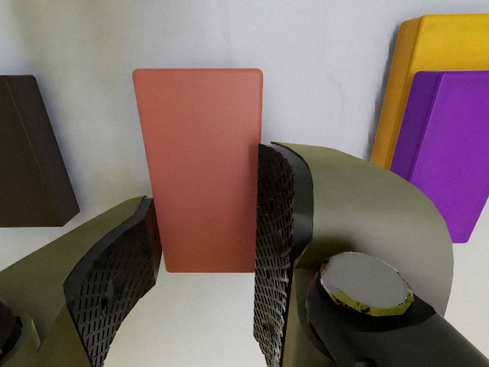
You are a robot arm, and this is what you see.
What distance lies between the dark brown block at (14,133) and the tips of the gripper? Report lengths in cm. No need to be exact. Spell it out. Answer: Eight centimetres
In the hand cam, gripper up or down to aim squarely at the yellow-orange block at (471,36)? Answer: Up
Along the approach axis, how far is the yellow-orange block at (471,36) ahead of the jaws? Report lengths in cm. No need to be exact. Spell it out. Answer: Two centimetres
